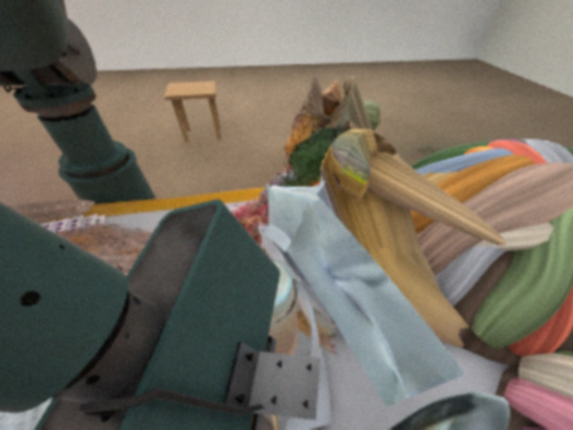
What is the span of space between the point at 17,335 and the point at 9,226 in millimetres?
27

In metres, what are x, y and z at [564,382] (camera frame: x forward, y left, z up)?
(0.277, -0.328, -0.197)

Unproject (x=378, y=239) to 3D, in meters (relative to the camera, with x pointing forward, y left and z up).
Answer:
(0.337, -0.122, -0.032)

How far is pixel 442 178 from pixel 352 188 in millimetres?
257

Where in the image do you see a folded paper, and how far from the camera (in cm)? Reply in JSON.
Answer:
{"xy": [378, 312], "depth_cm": 20.9}

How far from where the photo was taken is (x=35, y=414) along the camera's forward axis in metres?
0.353

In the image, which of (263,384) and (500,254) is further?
(500,254)

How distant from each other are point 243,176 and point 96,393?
1759 millimetres

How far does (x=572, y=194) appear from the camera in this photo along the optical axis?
0.318 m

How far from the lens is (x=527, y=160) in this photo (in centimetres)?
37.8

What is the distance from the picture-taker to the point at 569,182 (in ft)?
1.072

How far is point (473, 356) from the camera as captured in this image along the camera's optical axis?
370 millimetres

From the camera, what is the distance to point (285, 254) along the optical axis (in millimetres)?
363

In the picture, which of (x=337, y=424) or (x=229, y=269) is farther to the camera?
(x=337, y=424)

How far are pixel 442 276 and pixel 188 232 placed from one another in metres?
0.367

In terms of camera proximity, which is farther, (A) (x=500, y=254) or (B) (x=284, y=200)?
(A) (x=500, y=254)

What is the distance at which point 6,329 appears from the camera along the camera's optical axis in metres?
0.071

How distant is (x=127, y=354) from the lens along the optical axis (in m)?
0.098
